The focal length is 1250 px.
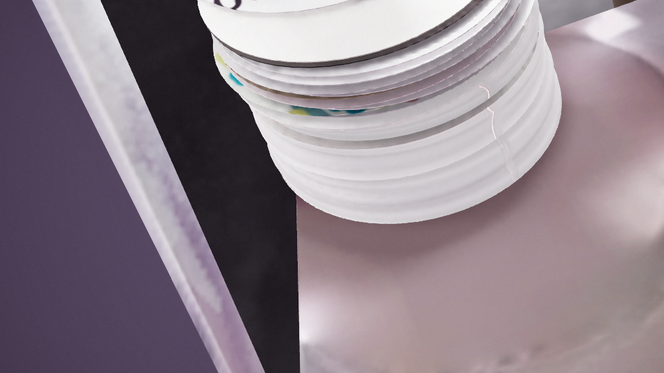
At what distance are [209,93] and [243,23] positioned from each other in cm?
29.7

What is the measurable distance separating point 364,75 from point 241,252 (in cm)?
44.5

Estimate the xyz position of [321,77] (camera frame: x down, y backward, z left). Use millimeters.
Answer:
(-44, -498, 4)

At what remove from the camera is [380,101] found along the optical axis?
0.502 meters

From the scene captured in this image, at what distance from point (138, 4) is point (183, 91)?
7.3cm

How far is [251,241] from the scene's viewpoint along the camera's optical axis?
36.13 inches

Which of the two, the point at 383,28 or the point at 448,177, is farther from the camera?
the point at 448,177

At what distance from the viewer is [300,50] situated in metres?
0.504

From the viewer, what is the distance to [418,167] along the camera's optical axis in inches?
20.79

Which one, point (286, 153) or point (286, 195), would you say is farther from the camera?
point (286, 195)

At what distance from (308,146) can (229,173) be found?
1.118 ft

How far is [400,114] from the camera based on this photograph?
50.9 centimetres

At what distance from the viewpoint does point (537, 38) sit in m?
0.547

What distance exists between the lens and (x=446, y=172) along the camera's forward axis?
20.97 inches

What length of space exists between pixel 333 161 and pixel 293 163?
24 mm

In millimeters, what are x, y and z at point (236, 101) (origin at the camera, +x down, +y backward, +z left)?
(-57, -828, 63)

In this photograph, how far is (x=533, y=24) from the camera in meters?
0.544

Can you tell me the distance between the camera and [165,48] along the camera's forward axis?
2.596ft

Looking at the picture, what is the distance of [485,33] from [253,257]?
1.483 feet

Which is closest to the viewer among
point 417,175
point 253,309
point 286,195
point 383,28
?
point 383,28

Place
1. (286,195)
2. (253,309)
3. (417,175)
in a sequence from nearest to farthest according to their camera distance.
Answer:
(417,175) → (286,195) → (253,309)

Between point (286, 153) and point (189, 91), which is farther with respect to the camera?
point (189, 91)

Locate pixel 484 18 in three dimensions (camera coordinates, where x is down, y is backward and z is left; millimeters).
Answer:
(-68, -503, -61)
